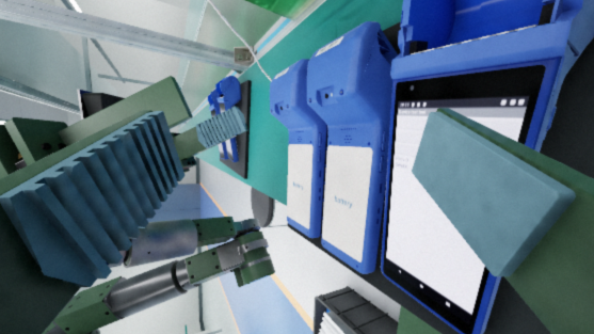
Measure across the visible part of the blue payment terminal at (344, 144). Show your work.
True size: about 22.0 cm
Edges: (335, 255), (355, 27)
Size in pixels = sqrt((355 - 335)^2 + (255 - 27)^2) = 229 px
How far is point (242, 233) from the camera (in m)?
0.449
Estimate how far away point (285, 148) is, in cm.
42.9
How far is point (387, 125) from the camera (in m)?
0.206
